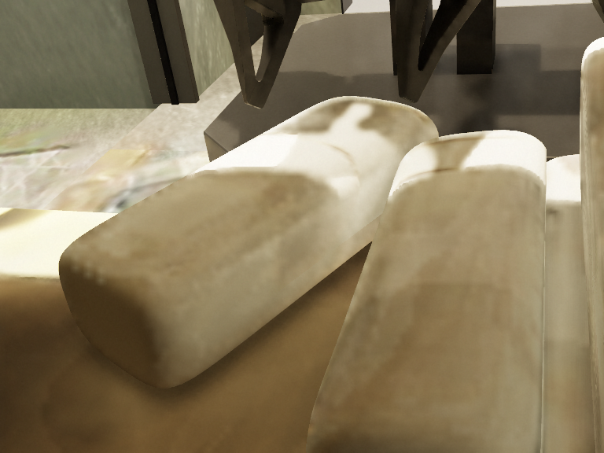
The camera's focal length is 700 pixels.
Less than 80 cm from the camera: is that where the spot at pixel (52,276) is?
Yes.
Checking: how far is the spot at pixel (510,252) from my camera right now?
27.4 cm.
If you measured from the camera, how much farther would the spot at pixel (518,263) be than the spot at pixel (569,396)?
4.4 cm.
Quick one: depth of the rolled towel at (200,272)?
30.7 cm.
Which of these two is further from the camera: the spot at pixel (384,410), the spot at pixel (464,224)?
The spot at pixel (464,224).
